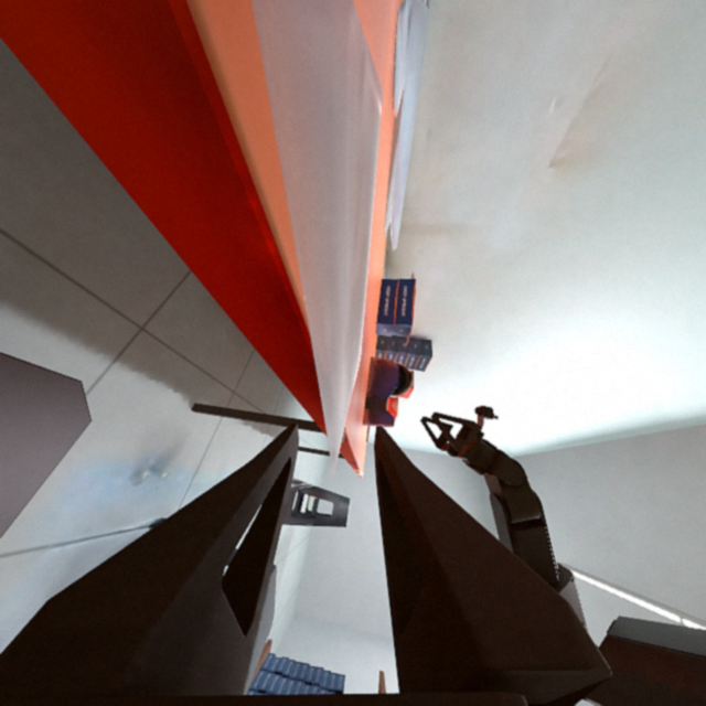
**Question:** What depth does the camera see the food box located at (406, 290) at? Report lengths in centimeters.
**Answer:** 71.6 centimetres

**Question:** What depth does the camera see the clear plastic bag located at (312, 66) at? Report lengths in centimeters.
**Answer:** 3.1 centimetres

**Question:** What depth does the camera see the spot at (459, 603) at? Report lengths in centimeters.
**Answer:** 3.4 centimetres

